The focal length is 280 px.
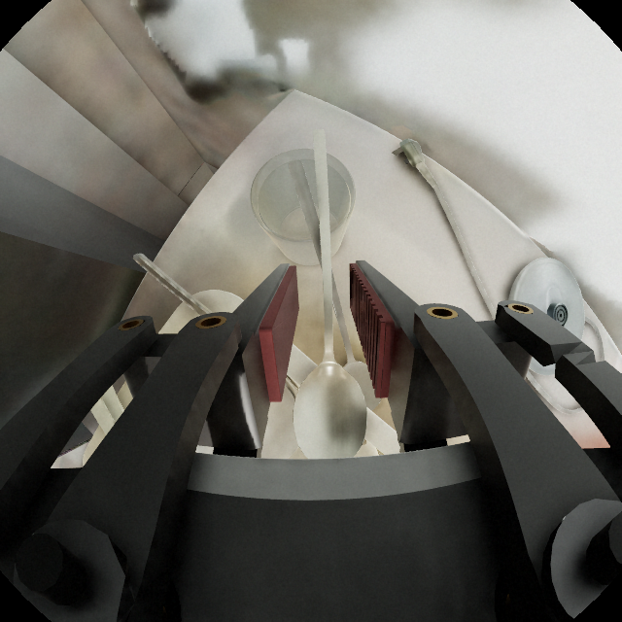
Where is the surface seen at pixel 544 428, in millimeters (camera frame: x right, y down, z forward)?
(23, 11, 19)

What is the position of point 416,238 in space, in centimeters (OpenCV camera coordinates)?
(11.9, -8.2, 29.2)

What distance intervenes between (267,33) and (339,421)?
424mm

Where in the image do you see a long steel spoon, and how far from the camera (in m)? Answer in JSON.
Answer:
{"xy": [337, 421], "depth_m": 0.184}

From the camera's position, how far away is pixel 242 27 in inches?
8.56

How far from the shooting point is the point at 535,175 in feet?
0.657

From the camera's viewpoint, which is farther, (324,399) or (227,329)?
(324,399)

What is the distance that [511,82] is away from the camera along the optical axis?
0.431ft

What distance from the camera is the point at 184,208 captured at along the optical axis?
1014 mm

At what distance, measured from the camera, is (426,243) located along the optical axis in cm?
29.2

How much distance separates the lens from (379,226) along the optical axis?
29.5 centimetres

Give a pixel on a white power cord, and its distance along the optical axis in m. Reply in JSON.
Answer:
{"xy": [411, 150], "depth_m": 0.274}

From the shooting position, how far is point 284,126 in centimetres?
30.6

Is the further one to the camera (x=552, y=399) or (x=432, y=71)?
(x=552, y=399)

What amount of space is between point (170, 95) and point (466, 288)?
2.541ft

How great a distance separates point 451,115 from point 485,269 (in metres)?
0.182

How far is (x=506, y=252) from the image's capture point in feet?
0.939

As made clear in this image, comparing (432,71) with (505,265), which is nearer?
(432,71)

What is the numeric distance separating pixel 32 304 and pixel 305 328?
28.5cm
